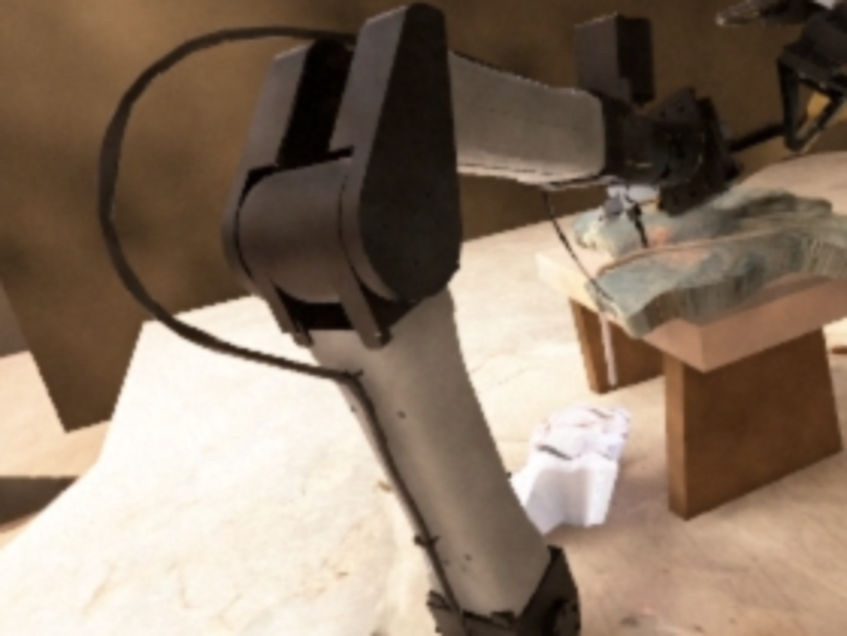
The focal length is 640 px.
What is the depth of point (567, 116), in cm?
40.3
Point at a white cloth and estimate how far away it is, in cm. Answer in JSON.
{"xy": [585, 483], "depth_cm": 62.3}
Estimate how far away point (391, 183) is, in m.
0.253
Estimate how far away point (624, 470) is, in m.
0.764
